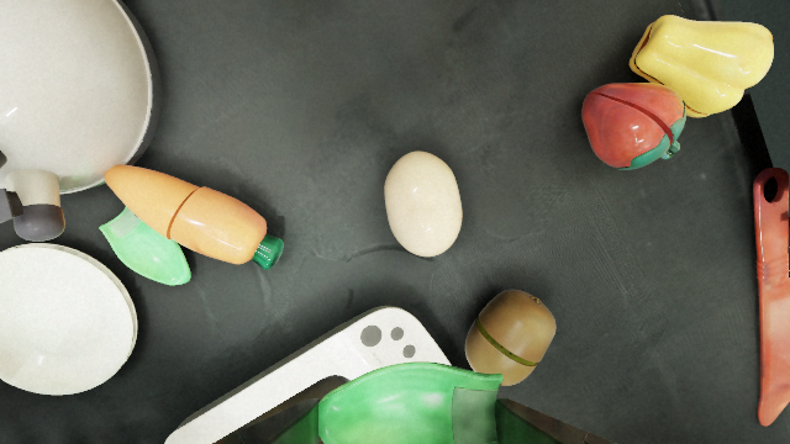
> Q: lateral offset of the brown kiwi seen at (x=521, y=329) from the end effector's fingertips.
Right 6.9 centimeters.
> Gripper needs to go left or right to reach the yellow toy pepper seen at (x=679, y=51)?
Right.
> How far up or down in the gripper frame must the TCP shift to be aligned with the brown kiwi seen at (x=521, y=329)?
Down 2.0 centimeters.
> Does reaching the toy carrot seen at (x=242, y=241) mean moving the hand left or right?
Left.
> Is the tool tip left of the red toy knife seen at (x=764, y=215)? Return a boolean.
True
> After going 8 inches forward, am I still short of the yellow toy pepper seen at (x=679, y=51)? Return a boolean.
False
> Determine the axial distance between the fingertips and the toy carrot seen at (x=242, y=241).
10.0 centimeters.
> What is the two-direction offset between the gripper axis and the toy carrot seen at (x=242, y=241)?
Left 8.9 centimeters; up 3.5 centimeters.
